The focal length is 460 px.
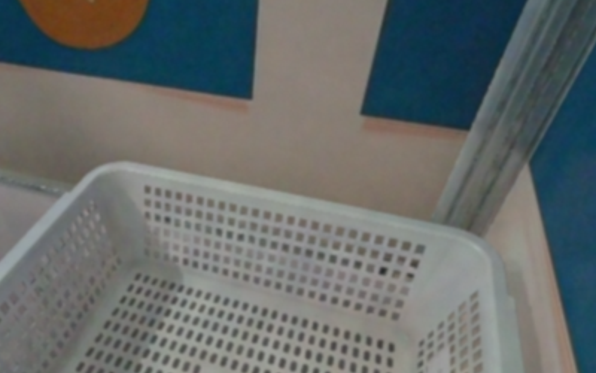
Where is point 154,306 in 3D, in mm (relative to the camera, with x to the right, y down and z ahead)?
(-137, 113, 408)

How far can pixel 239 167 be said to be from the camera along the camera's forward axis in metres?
0.547

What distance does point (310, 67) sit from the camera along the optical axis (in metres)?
0.469

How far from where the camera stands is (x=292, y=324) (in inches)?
16.73

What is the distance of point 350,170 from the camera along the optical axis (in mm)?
524

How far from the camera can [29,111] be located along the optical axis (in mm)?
555

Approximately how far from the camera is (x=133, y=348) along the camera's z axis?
368mm

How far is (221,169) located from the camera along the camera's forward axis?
1.812ft

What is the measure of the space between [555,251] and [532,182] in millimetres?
90

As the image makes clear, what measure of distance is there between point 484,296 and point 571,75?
0.184 m

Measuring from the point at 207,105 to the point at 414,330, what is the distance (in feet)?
1.005

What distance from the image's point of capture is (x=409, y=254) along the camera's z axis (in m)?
0.398

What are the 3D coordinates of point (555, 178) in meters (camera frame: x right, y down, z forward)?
(0.177, -0.001, 0.384)

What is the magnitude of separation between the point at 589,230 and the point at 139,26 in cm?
41.3

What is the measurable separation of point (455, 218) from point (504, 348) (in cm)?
20.3

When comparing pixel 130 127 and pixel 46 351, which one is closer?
pixel 46 351

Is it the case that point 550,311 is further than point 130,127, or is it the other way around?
point 130,127

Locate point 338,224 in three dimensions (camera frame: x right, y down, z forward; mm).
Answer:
(30, 34, 399)

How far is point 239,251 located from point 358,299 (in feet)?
0.462

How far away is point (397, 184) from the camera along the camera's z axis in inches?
20.64
